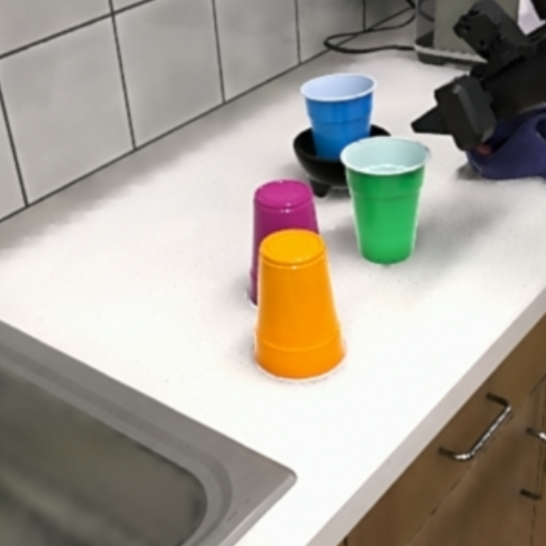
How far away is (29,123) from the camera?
1.138 m

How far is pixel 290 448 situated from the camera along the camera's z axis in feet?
2.486

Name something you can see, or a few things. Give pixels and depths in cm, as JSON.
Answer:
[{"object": "orange cup", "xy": [286, 315], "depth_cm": 80.4}, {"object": "green cup", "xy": [379, 181], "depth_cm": 92.7}]

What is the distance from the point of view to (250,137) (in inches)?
51.96

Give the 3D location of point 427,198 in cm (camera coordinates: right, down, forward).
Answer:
(18.7, -9.1, 111.7)

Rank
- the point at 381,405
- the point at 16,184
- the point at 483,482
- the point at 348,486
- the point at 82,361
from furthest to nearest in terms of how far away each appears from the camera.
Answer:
the point at 16,184, the point at 483,482, the point at 82,361, the point at 381,405, the point at 348,486

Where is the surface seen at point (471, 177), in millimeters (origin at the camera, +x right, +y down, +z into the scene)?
(249, -121, 1158)

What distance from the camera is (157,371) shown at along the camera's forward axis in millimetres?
857

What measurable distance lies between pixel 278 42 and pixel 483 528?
82.8 centimetres

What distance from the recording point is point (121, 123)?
1268mm

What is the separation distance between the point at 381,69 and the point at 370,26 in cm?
22.6

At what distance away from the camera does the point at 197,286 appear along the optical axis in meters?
0.982

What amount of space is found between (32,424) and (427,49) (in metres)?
0.943

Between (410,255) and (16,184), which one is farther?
(16,184)

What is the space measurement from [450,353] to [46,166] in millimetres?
605

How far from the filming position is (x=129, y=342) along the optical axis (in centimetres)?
90.0

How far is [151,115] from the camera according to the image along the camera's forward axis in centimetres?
131.0

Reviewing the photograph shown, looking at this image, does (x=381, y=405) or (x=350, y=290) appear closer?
(x=381, y=405)
